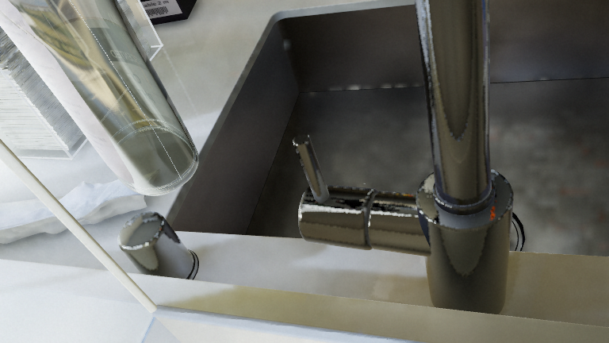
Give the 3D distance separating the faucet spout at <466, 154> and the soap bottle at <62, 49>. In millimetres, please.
191 mm.

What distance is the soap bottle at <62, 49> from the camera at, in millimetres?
211 mm.

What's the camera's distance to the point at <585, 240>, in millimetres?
529 mm.

